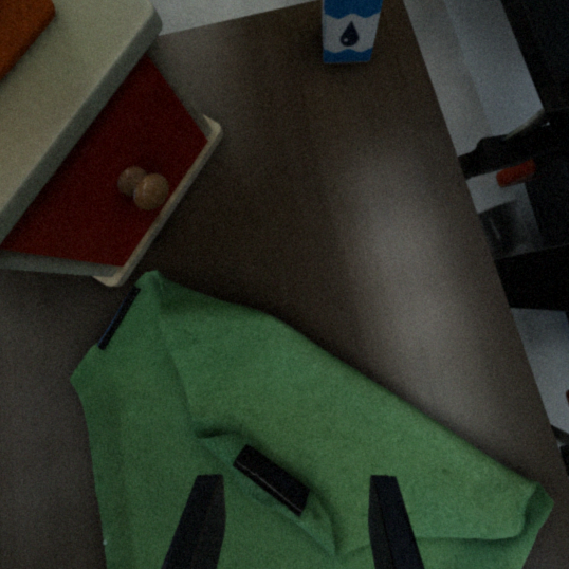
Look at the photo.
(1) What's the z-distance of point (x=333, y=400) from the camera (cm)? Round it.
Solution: 21 cm
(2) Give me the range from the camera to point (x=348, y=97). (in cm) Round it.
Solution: 22 cm
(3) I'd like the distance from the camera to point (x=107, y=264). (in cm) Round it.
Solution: 22 cm
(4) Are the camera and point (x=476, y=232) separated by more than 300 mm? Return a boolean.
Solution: False
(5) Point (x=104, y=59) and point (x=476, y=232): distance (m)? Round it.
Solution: 0.25 m
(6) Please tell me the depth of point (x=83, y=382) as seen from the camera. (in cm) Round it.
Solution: 23 cm
